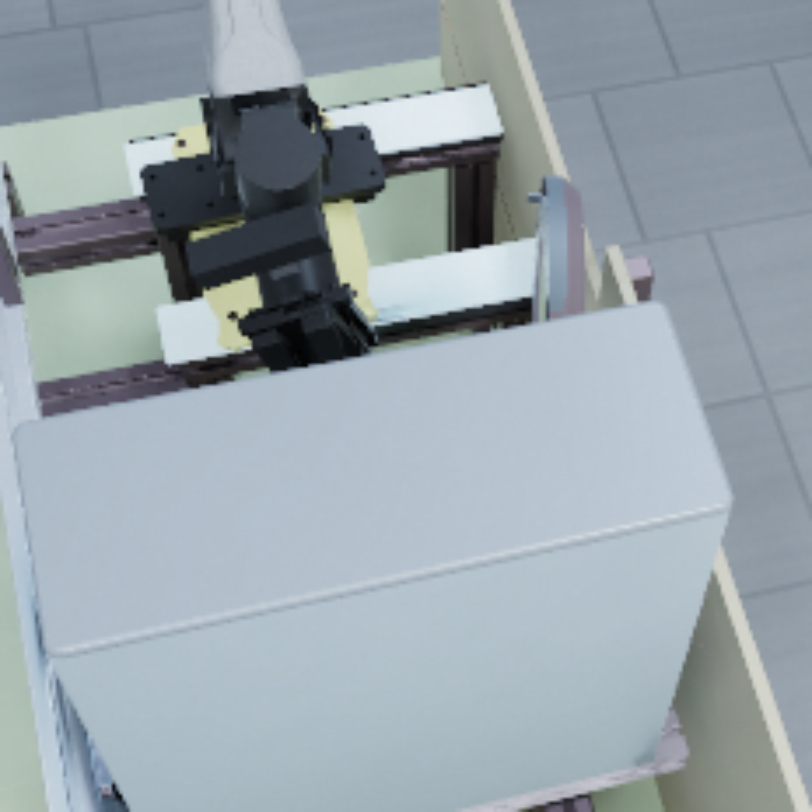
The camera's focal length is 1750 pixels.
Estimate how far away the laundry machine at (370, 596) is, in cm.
94.8
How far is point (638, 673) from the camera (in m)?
1.174
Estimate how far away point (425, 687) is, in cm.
109.0
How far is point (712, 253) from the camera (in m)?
2.707
